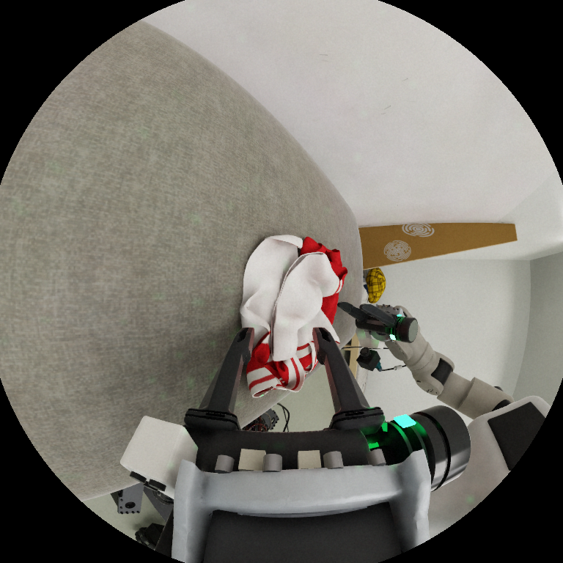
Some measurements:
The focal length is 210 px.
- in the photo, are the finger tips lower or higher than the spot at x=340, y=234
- Lower.
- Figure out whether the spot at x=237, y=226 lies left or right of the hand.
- Left.
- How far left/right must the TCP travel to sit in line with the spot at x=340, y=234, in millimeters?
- Right by 123 mm.
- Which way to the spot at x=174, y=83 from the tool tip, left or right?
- Left.
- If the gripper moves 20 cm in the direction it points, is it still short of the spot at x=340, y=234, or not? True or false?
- True.
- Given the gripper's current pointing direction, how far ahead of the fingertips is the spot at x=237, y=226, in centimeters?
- 3.6 cm.
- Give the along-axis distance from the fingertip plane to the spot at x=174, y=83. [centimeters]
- 0.8 cm.
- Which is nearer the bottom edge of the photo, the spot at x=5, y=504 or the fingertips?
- The spot at x=5, y=504.
